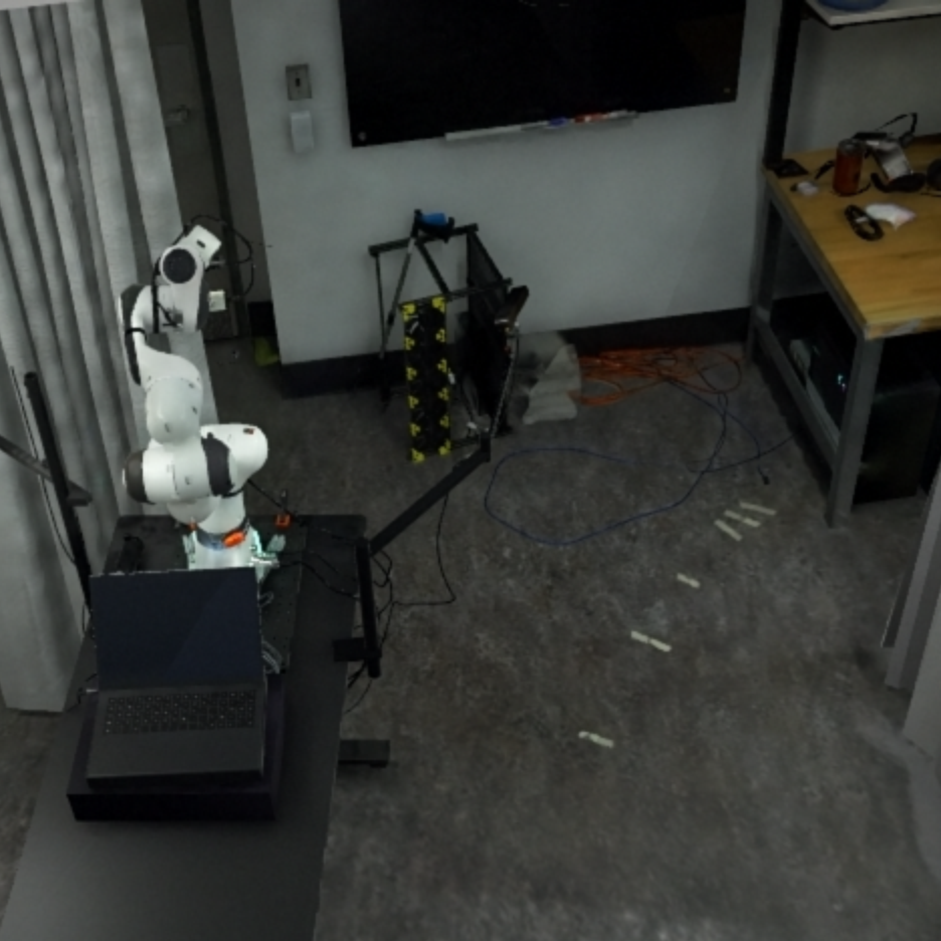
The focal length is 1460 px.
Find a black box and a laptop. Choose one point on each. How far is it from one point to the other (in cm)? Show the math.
Black box: pixel (260, 799), depth ≈ 280.7 cm
Laptop: pixel (208, 664), depth ≈ 294.4 cm
Gap across the image ≈ 26.7 cm
Depth gap = 294.4 - 280.7 = 13.7 cm
Total distance = √(gap across the image² + depth gap²) = √(26.7² + 13.7²) = 30.0 cm
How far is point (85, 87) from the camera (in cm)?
300.0
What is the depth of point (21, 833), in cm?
392.1
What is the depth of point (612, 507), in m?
4.645
